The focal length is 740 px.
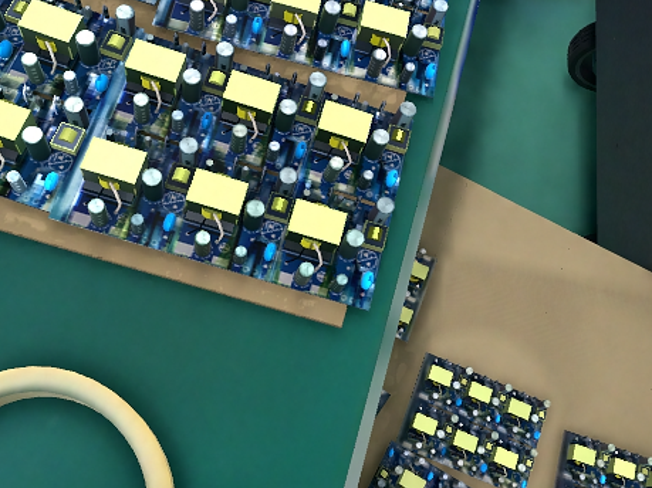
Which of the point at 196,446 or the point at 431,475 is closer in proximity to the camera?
the point at 196,446

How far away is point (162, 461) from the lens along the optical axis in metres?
0.275

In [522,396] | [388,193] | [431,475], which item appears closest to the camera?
[388,193]

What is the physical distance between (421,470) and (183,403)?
0.463m

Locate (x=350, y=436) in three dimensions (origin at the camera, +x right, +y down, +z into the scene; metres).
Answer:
(0.010, 0.077, 0.301)

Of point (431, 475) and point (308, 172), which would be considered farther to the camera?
point (431, 475)

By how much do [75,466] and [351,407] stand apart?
10.6cm

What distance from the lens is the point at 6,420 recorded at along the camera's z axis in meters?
0.285

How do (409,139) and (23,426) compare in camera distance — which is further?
(409,139)

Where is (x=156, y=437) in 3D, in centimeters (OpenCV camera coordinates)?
(-6.4, 7.3, 29.1)

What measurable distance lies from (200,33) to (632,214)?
0.686m

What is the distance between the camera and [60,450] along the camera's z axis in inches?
11.21

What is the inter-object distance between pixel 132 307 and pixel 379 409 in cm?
45.3

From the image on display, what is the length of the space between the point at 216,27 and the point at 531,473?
1.859 ft

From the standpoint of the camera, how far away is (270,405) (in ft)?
0.985

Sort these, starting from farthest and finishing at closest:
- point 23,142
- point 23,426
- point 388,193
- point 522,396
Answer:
point 522,396, point 388,193, point 23,142, point 23,426

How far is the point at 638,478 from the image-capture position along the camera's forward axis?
2.357 ft

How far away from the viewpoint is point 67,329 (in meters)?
0.299

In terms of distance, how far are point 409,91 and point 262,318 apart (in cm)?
12.9

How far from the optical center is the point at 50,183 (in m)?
0.301

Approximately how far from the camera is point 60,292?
0.303 metres

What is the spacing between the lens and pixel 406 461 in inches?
27.91

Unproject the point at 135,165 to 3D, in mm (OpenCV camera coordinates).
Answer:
(-76, -32, 299)
